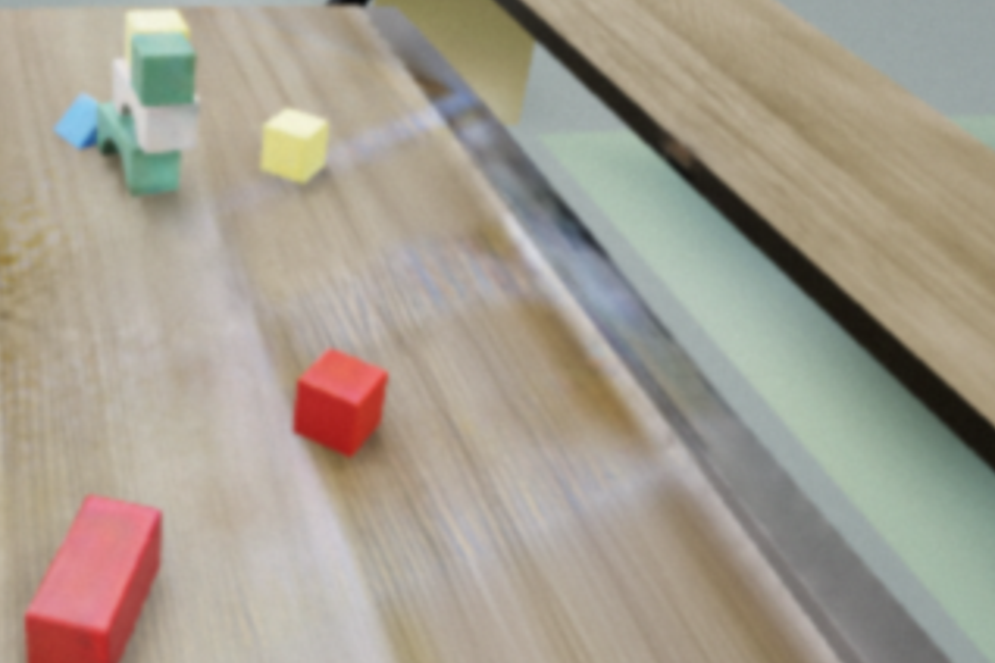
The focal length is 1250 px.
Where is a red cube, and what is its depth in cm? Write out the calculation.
Location: (352, 411)
Endpoints: (321, 443), (357, 360)
Apparent size = √((357 - 321)² + (443 - 360)²) = 90 px
Actual size ≈ 3.9 cm
Distance = focal length × actual size / apparent size = 1250 × 3.9 / 90 = 54.2 cm
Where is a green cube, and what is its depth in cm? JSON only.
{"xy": [161, 70], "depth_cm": 66.0}
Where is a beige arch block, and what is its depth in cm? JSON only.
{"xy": [183, 136], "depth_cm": 69.1}
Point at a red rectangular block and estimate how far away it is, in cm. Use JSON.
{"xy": [89, 608], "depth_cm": 41.8}
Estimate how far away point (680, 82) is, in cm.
58.4
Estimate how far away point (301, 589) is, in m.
0.475
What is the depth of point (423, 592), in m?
0.480
